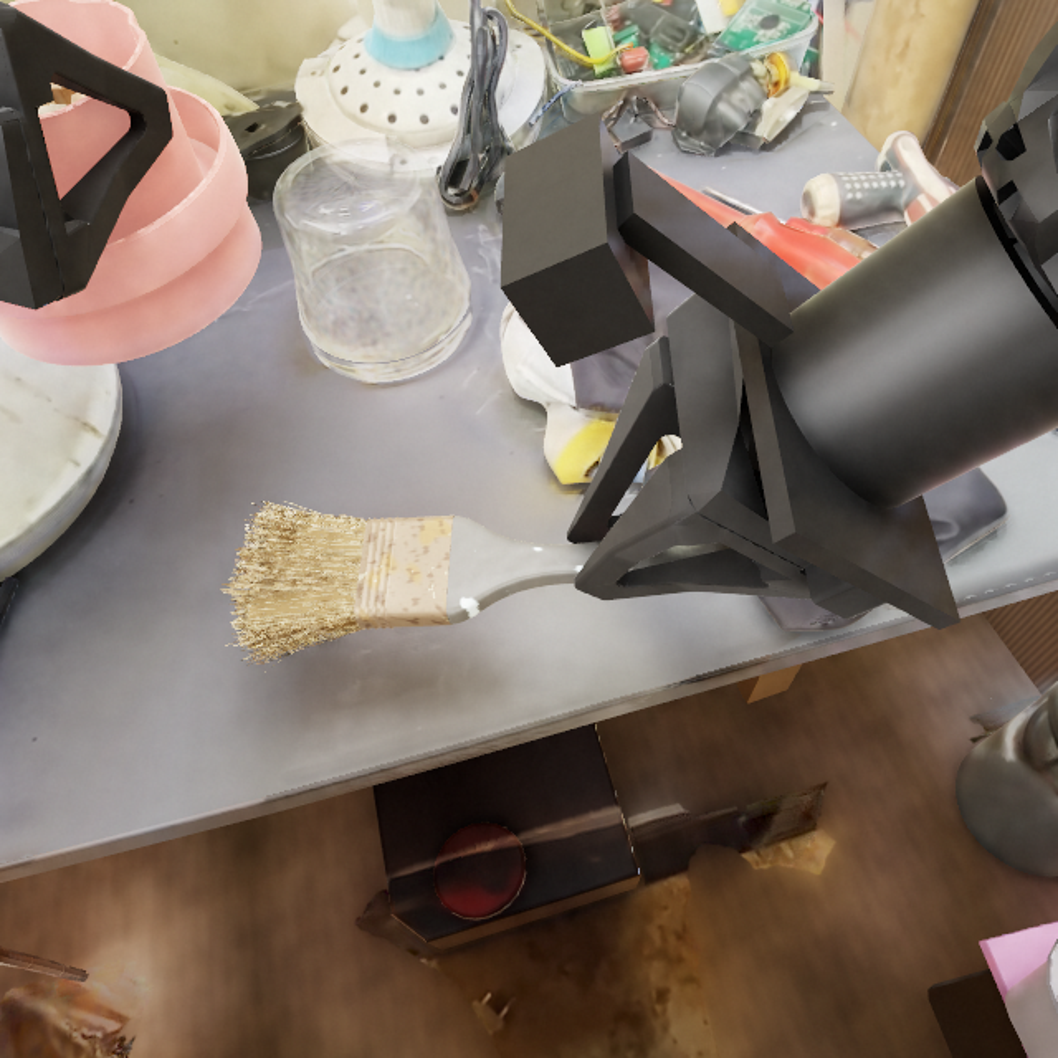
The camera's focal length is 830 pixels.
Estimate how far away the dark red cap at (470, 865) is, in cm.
66.2
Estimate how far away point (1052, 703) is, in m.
0.606
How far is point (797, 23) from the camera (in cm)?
53.6
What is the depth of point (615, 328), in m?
0.166
